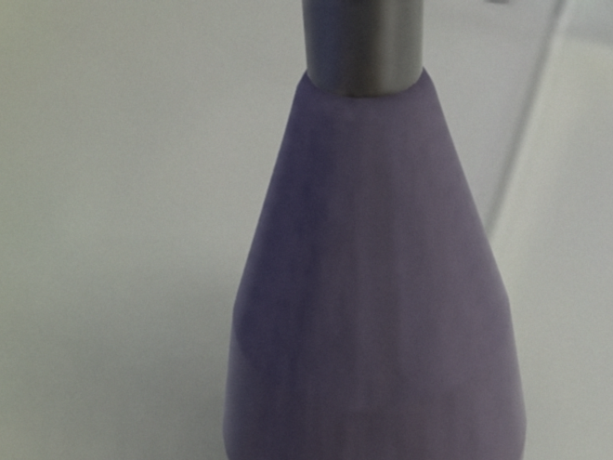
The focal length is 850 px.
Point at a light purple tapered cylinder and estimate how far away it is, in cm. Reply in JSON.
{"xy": [374, 420], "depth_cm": 4.7}
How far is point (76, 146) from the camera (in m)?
0.23
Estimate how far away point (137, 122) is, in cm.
23.2
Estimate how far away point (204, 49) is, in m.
0.24
